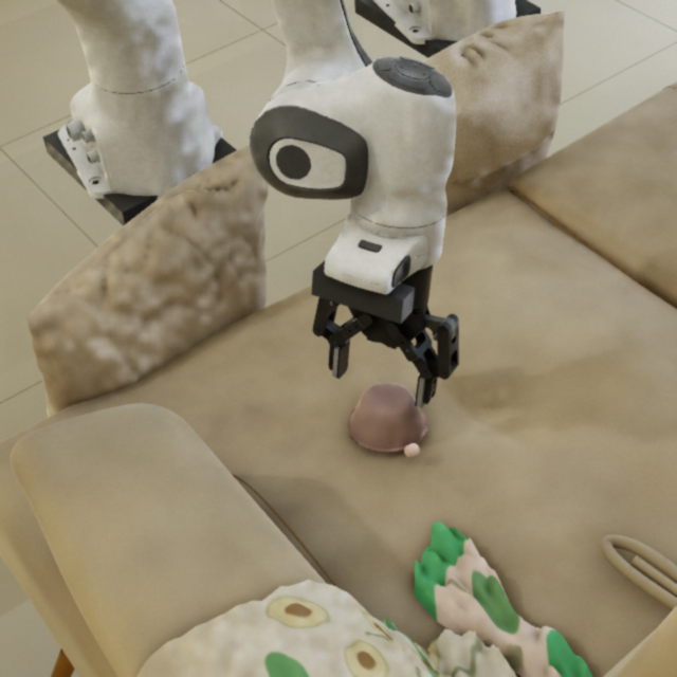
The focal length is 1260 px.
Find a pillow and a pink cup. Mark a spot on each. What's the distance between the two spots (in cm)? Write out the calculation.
Pillow: at (85, 349), depth ≈ 133.4 cm
Pink cup: at (378, 409), depth ≈ 124.7 cm
Offset across the image ≈ 31.4 cm
Depth offset = 133.4 - 124.7 = 8.7 cm
Total distance = √(offset across the image² + depth offset²) = √(31.4² + 8.7²) = 32.6 cm
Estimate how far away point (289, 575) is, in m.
0.974
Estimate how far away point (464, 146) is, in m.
1.527
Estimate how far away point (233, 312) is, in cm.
144.9
